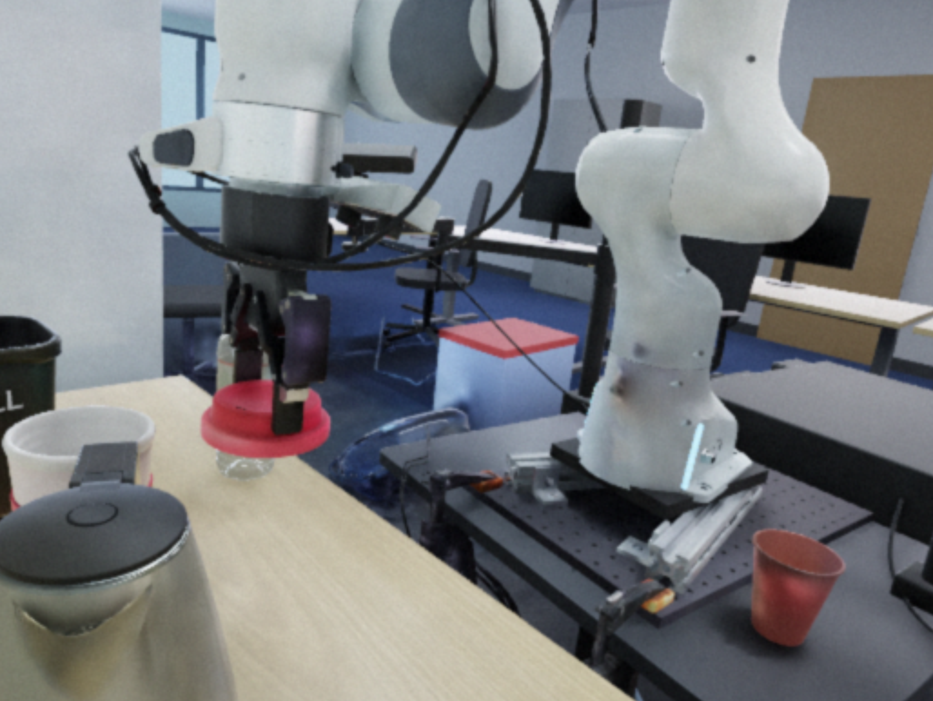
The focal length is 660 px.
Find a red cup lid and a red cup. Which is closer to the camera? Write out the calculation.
Red cup lid: pixel (238, 411), depth ~ 46.9 cm
Red cup: pixel (797, 603), depth ~ 58.7 cm
Compare the depths: 46.9 < 58.7
Closer: red cup lid
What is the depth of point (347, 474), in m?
2.373
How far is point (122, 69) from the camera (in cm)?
96.7
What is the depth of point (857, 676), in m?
0.579
